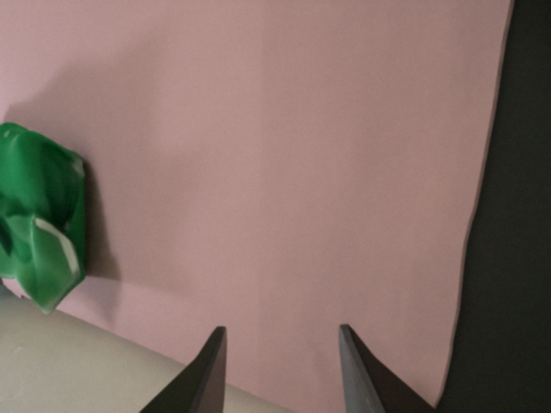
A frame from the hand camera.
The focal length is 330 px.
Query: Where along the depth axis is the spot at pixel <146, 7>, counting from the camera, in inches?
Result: 11.5 inches
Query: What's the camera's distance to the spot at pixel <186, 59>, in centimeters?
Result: 29.0 centimeters
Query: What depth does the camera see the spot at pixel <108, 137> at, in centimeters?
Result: 35.8 centimeters
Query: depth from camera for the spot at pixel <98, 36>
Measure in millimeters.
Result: 326 millimeters
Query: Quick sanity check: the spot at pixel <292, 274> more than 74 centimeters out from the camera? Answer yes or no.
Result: no
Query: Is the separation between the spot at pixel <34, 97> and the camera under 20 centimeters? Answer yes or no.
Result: no
